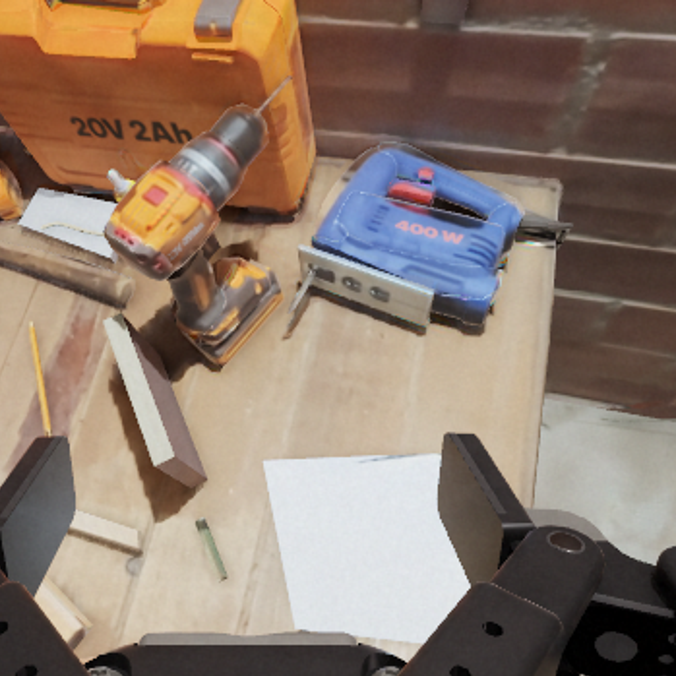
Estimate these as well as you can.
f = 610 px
(1) need to line the fingers up with pixel (x=308, y=613), which way, left or right?
Solution: right
(2) vertical offset of the orange cordless drill at (x=167, y=214) from the tool axis in the tool frame in cm? Just the number. Use signs: + is up.
Solution: +1.8
(3) how far do my fingers have to go to hit pixel (x=403, y=500), each way
[cm] Just the number. Use signs: + is right and up and forward.
Solution: (+13.0, -24.8, +35.1)
(4) Which way, and how far, should the hand shift sideways to be centered on the orange cordless drill at (x=167, y=214) in cm? Just the number. Use signs: + is right.
Solution: -7.3
(5) Exercise: find the lateral displacement from the fingertips to pixel (x=376, y=489). [cm] Just the number. Use signs: + is right.
Solution: +10.6
(6) How much distance separates the camera from pixel (x=376, y=489) in cm? Just the number.
Solution: 58.0
(7) How far is the orange cordless drill at (x=167, y=214) in front of your fingers, counting only the direction they point in cm? Just the number.
Solution: 32.8
